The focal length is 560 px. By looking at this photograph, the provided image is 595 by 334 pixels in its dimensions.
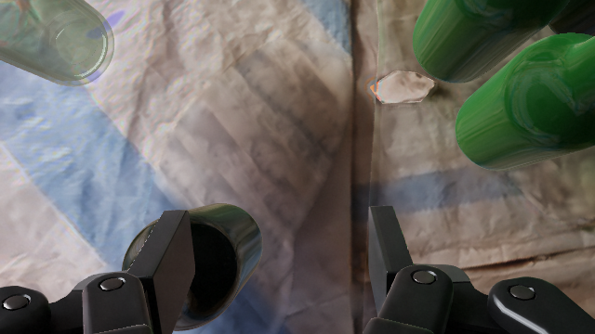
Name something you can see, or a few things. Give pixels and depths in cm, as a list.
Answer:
- green glass bottle [527, 94]: 30.9 cm
- paper scrap [407, 90]: 46.7 cm

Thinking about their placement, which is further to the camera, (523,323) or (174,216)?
(174,216)

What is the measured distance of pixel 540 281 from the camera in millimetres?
112

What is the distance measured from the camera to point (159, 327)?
131 mm

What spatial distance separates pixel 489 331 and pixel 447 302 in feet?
0.034

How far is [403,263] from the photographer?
127 millimetres

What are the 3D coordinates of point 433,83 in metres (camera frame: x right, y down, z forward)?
(0.113, -0.070, 0.463)

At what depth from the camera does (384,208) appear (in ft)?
0.508

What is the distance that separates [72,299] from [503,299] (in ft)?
0.297

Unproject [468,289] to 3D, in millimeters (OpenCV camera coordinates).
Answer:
(37, 27, 121)

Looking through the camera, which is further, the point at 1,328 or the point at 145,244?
the point at 145,244

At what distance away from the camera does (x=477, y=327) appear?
0.109 meters

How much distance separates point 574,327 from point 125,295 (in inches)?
3.34

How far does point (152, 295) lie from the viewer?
0.127 metres

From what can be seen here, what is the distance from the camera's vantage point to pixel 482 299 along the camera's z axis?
0.385 ft

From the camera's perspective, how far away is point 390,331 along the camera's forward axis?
3.64 inches

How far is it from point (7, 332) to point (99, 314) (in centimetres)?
1.7

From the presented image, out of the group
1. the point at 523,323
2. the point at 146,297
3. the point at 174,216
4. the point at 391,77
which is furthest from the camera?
the point at 391,77
